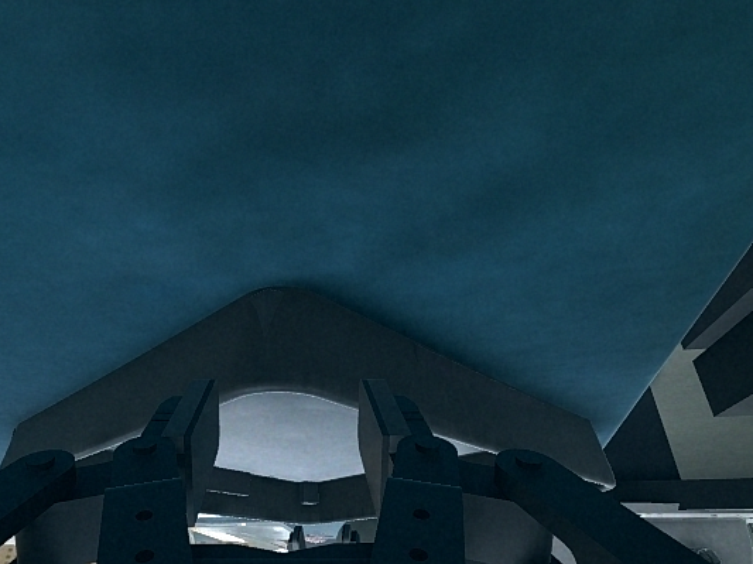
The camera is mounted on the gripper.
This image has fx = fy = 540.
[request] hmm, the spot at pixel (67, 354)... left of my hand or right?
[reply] Left
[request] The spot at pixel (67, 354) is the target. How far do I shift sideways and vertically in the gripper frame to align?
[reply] Left 10.3 cm, down 1.4 cm
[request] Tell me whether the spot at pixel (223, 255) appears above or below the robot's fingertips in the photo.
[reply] Above
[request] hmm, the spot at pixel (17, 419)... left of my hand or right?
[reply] Left
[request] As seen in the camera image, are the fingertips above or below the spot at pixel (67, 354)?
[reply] Below
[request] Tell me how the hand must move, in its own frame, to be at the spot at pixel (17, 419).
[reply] Left 17.4 cm, down 8.4 cm, forward 17.8 cm
